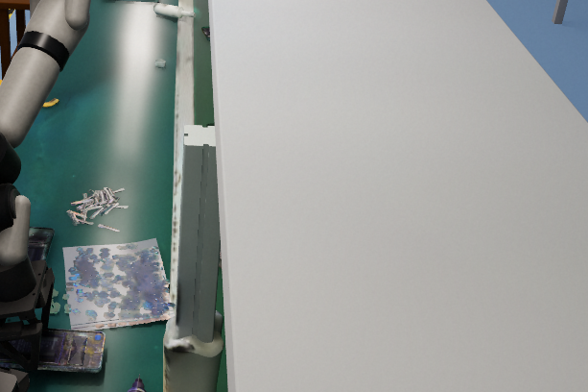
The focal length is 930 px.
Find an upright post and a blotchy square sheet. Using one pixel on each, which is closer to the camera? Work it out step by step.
Upright post: pixel (198, 283), depth ≈ 98.7 cm
Blotchy square sheet: pixel (98, 297), depth ≈ 132.7 cm
Compare the depths: 98.7 < 132.7
Closer to the camera: upright post
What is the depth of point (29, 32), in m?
1.178
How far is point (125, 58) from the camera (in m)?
2.071
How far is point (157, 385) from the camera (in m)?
1.182
